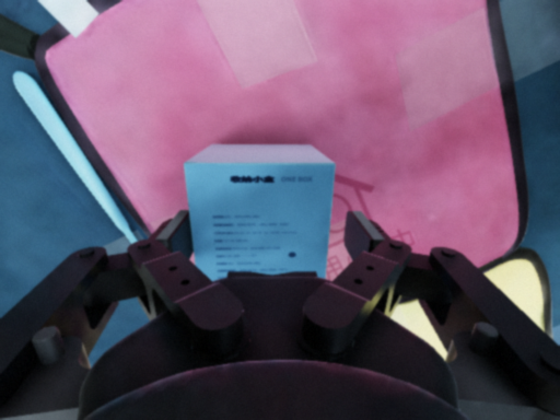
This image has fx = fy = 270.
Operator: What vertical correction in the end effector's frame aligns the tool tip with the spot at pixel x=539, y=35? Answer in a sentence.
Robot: You'd move 108mm up.
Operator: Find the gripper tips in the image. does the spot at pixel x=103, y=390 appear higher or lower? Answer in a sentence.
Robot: In the image, the spot at pixel x=103, y=390 appears lower than the gripper tips.
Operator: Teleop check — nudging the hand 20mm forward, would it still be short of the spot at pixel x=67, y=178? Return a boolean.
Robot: true
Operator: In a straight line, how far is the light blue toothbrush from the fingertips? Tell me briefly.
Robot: 177mm, roughly.
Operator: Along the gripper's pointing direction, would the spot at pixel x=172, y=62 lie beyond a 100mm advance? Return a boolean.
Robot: false
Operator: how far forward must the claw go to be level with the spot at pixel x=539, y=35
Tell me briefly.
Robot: 60mm along the approach axis.
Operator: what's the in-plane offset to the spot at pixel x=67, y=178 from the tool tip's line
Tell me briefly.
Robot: Just 150mm left and 14mm up.
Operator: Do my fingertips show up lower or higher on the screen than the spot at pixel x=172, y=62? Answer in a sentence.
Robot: The fingertips are lower in the photo.
